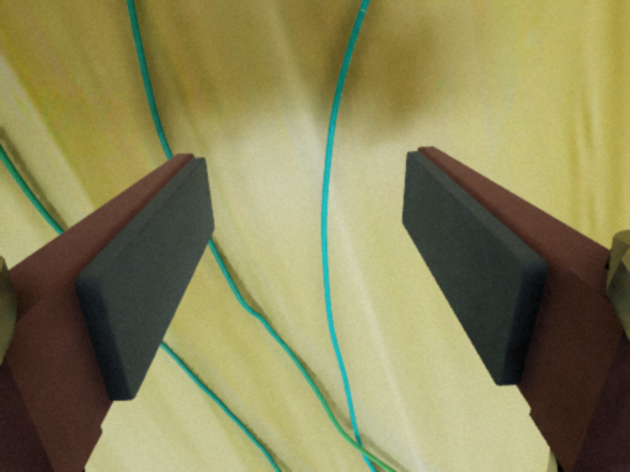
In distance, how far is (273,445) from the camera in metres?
0.216

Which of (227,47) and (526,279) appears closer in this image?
(526,279)

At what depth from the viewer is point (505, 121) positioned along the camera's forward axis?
0.489ft

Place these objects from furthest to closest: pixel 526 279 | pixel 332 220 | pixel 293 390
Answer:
pixel 293 390 > pixel 332 220 > pixel 526 279

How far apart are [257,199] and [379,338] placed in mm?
85

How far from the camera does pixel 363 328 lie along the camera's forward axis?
0.186m

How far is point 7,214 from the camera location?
0.159 m

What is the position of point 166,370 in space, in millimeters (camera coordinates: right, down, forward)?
(-70, 63, 193)

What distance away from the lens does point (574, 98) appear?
0.146 meters

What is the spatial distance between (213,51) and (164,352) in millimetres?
131

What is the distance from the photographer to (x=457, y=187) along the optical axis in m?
0.075

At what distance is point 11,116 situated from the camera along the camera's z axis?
144 mm

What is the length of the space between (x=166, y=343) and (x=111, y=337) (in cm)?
14.6

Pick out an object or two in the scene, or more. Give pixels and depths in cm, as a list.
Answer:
- teal wire (326, 280): 17.1 cm

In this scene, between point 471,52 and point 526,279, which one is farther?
point 471,52

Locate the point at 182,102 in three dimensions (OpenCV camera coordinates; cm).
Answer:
(-4.6, -4.7, 14.4)

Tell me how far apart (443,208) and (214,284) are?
121 millimetres

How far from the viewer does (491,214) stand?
2.48 inches
